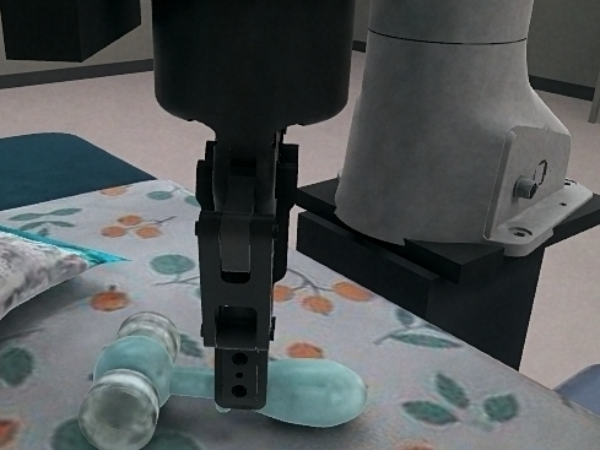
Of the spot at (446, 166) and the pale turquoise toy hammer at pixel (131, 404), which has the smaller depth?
the pale turquoise toy hammer at pixel (131, 404)
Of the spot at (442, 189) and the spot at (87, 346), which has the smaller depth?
the spot at (87, 346)
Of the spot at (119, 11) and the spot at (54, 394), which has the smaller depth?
the spot at (119, 11)
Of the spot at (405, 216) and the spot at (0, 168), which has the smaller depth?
the spot at (405, 216)
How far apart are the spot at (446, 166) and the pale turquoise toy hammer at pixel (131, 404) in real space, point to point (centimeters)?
28.5cm
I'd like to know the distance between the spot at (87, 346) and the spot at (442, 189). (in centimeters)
25.9cm
